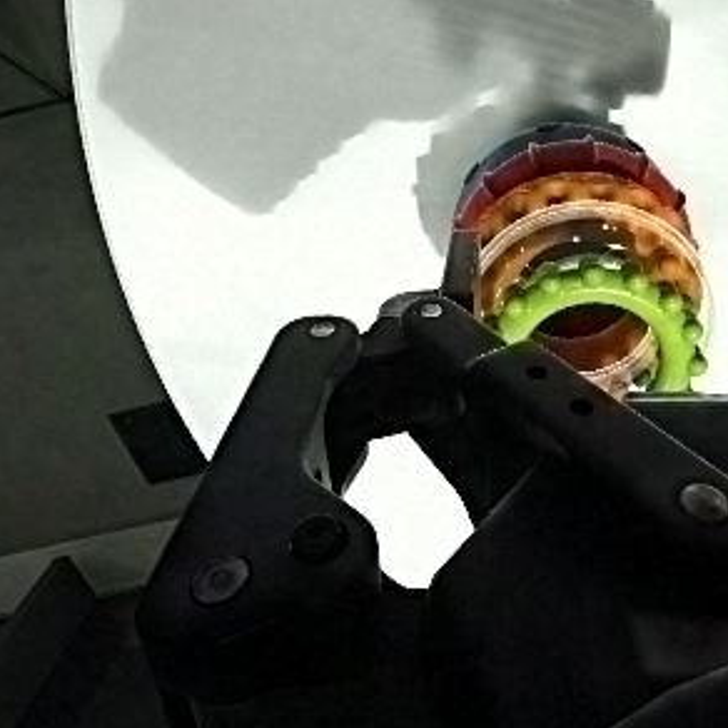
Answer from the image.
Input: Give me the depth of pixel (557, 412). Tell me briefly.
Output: The depth is 8.2 centimetres.
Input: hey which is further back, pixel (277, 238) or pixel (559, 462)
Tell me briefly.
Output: Pixel (277, 238), by depth.
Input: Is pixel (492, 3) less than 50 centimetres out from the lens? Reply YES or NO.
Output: YES
